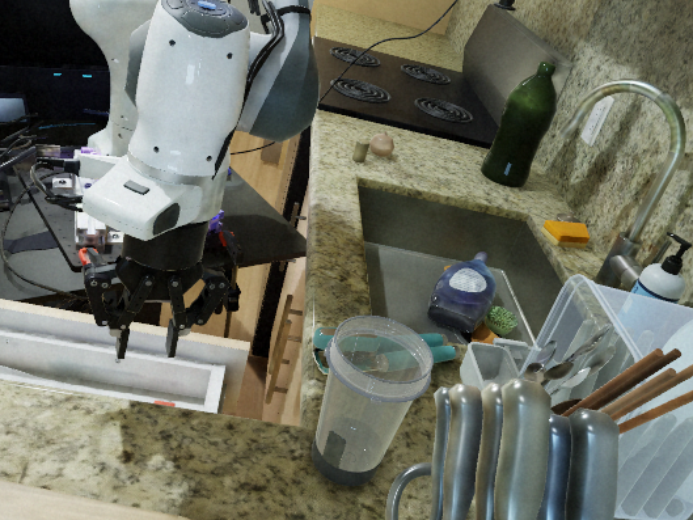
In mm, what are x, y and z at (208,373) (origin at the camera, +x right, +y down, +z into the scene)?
(-184, 153, 870)

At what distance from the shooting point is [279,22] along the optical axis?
622 mm

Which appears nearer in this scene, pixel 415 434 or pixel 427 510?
pixel 427 510

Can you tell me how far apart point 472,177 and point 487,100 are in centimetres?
59.7

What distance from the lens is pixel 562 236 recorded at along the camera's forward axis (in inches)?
50.81

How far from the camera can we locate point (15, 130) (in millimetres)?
1397

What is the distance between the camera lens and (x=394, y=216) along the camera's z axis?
55.36 inches

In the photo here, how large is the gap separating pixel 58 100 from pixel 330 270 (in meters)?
0.86

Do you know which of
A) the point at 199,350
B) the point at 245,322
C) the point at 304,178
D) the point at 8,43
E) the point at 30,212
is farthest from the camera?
the point at 245,322

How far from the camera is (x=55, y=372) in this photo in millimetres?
859

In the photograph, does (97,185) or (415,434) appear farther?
(415,434)

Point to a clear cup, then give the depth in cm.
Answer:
[394,355], 66.9 cm

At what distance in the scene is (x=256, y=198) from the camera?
1414 millimetres

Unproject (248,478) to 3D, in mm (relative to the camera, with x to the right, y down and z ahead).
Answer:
(-97, 217, 645)

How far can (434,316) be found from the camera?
48.72 inches

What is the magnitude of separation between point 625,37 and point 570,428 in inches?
50.86

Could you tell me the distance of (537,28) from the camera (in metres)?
1.92

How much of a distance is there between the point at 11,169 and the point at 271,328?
0.97m

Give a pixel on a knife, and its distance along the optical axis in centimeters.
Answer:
[519,402], 34.1 centimeters

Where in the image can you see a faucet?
(626,249)
